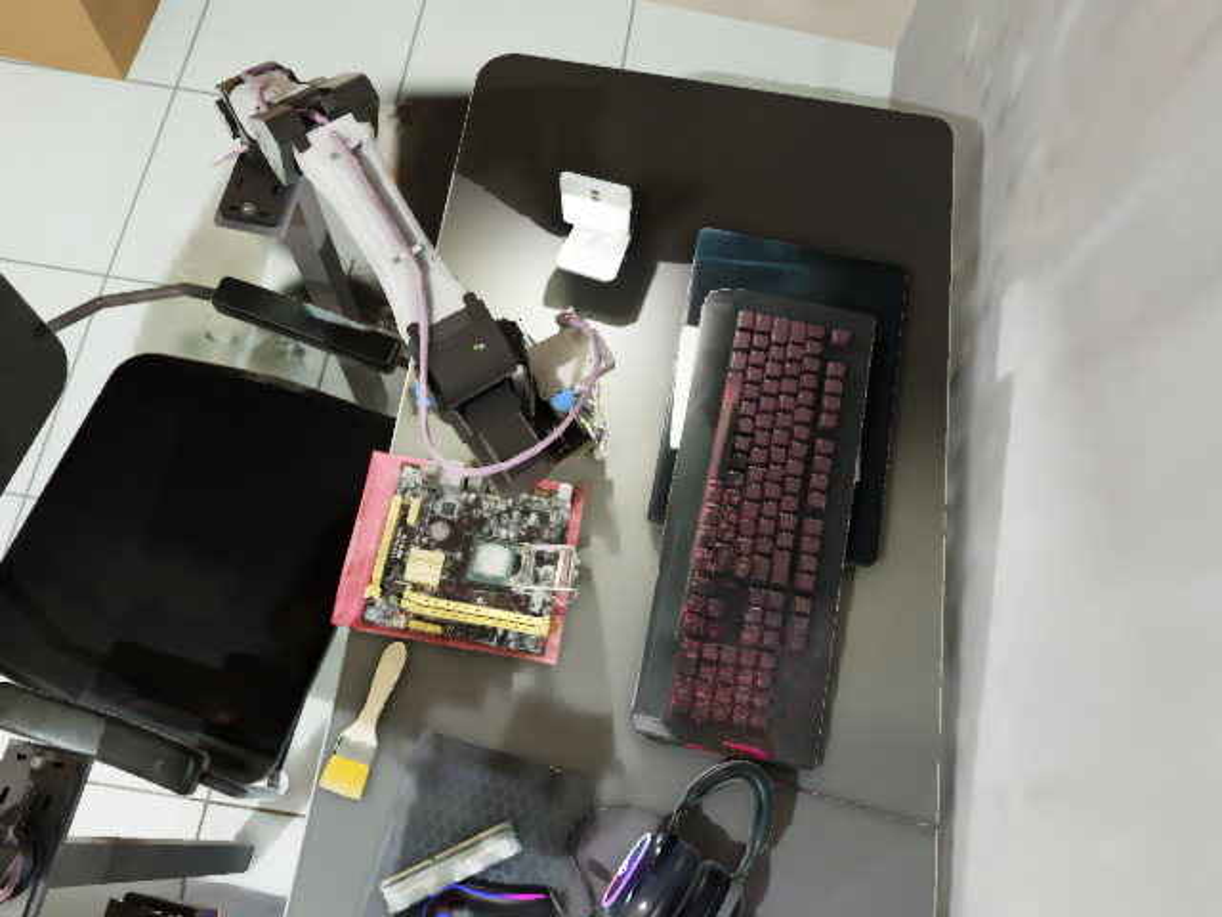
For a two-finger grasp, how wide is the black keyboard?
around 186 mm

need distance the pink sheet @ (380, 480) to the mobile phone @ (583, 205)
around 363 mm

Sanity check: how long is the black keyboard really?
around 485 mm

